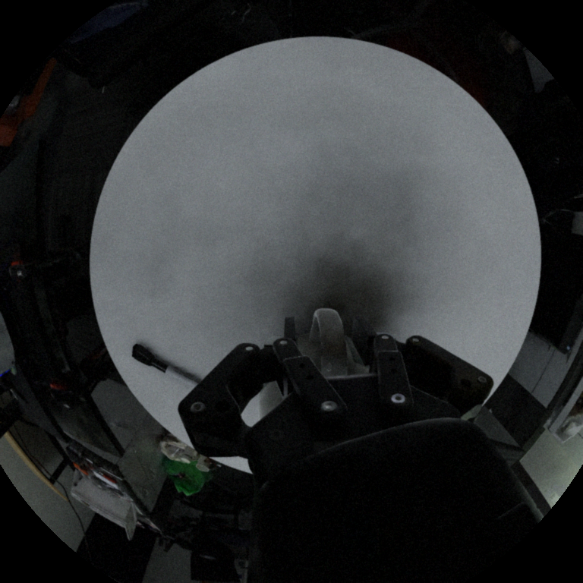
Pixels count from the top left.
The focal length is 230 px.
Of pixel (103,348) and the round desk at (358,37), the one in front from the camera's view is pixel (103,348).
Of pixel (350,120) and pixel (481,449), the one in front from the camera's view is pixel (481,449).
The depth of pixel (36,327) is 8 in.
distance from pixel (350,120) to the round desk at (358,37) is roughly 45 in
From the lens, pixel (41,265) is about 7 in away.
